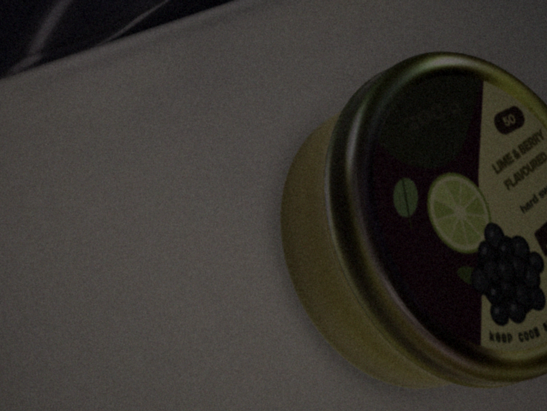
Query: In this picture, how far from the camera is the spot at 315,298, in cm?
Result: ~29.2 centimetres
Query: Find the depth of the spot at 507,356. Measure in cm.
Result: ~28.0 centimetres
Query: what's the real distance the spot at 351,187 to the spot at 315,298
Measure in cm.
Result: ~4.0 centimetres
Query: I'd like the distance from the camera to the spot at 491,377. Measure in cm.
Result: ~27.6 centimetres
